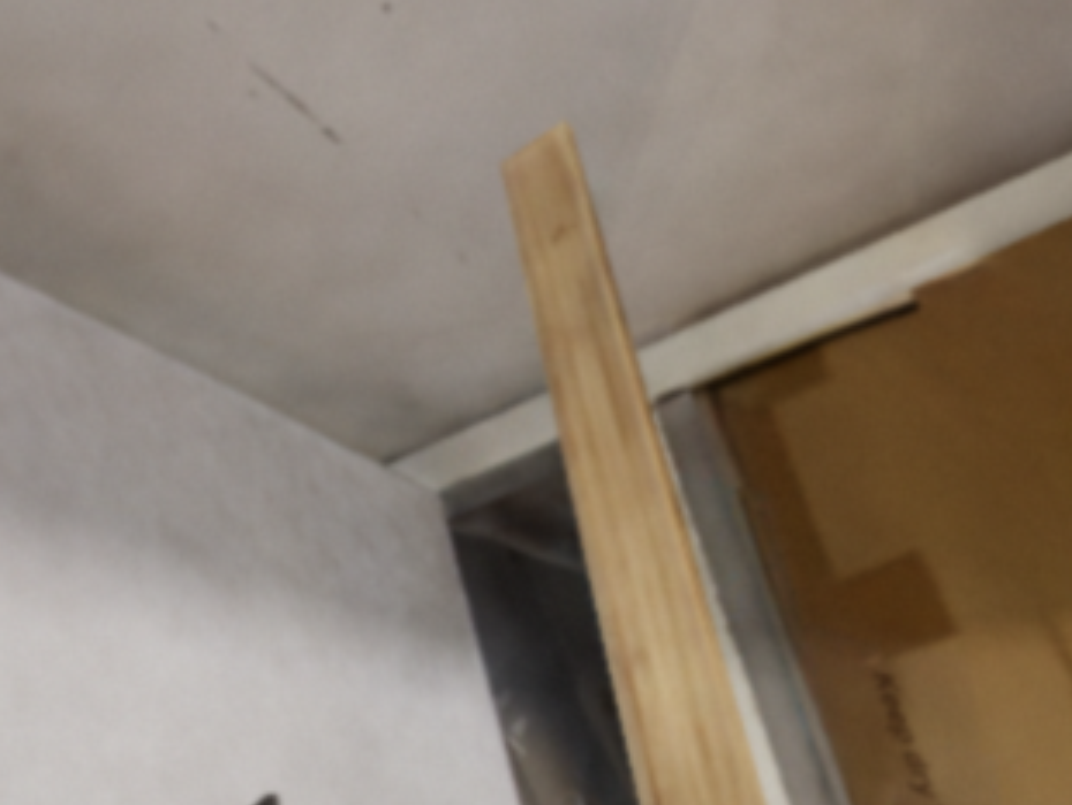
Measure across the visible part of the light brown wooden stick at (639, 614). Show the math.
True size ≈ 3.2 cm
Edge pixels: (602, 625), (705, 596)
Apparent size = √((705 − 602)² + (625 − 596)²) = 107 px
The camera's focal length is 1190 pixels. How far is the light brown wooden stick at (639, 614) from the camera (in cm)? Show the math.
Depth = focal length × true size ÷ apparent size = 1190 × 3.2 ÷ 107 = 35.6 cm
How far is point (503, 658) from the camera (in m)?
0.971
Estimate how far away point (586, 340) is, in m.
0.407
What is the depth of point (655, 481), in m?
0.361
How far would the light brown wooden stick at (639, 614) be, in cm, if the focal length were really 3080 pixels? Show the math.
Depth = focal length × true size ÷ apparent size = 3080 × 3.2 ÷ 107 = 92.1 cm
